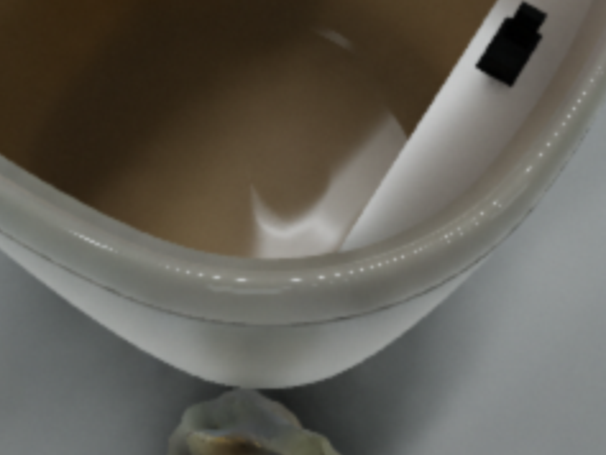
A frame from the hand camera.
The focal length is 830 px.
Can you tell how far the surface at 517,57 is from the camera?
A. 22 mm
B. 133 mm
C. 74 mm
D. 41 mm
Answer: B. 133 mm
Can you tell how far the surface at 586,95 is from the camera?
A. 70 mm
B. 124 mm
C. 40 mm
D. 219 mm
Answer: B. 124 mm
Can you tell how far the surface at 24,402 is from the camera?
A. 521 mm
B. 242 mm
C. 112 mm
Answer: B. 242 mm
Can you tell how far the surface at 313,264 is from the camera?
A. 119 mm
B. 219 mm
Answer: A. 119 mm
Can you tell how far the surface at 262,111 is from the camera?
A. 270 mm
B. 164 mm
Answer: A. 270 mm
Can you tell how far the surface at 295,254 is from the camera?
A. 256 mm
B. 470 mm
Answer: A. 256 mm
